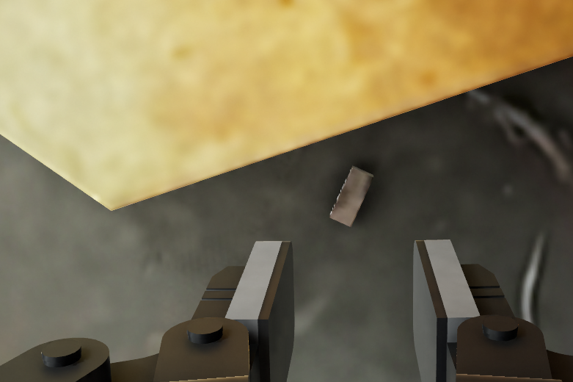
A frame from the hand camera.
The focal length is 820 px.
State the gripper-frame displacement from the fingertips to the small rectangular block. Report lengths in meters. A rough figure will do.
Travel 0.00 m left, 0.00 m up and 0.05 m forward.

